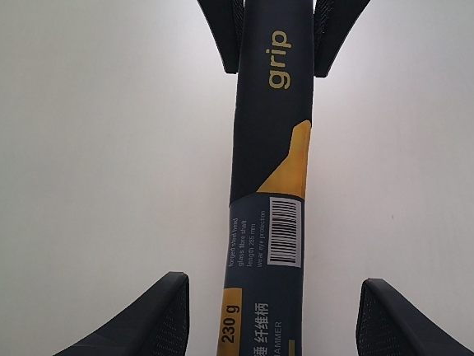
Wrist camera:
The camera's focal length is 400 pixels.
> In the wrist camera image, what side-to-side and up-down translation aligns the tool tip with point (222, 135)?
Shift it 34 millimeters left and 19 millimeters up.
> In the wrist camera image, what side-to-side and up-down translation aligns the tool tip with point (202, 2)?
Shift it 24 millimeters left and 88 millimeters up.
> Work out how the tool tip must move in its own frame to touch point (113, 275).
Move 89 millimeters left, 46 millimeters down and 91 millimeters forward.
